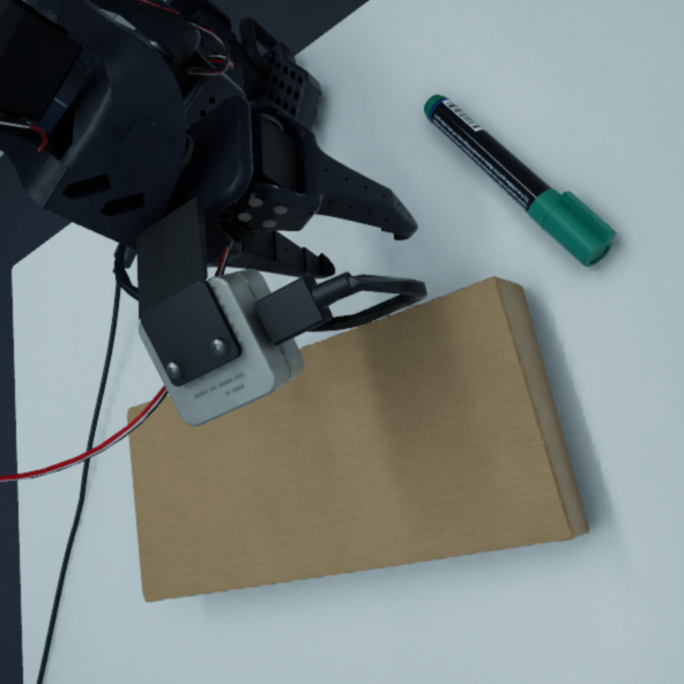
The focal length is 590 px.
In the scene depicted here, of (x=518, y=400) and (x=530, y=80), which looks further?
(x=530, y=80)

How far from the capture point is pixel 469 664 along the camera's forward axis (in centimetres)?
28.7

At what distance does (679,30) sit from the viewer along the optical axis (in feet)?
0.932

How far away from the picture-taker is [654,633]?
24.9cm

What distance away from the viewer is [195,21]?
27.1 cm

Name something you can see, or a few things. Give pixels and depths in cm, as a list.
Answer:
- marker (507,169): 30.1 cm

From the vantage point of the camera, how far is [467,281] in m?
0.322

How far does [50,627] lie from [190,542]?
20.6 cm

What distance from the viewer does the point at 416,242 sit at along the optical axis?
343 mm

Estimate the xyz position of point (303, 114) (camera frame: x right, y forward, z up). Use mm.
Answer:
(-25, 386, 149)

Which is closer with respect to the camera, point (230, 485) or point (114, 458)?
point (230, 485)

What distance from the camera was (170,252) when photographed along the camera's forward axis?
0.199m

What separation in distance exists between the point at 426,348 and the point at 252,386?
111 mm

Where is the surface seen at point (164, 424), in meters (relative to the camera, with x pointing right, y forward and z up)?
(-0.109, 0.365, -0.051)

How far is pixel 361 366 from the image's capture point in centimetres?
29.5

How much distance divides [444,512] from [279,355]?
0.384ft

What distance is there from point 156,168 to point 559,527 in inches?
8.02

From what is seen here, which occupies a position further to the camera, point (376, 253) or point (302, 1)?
point (302, 1)
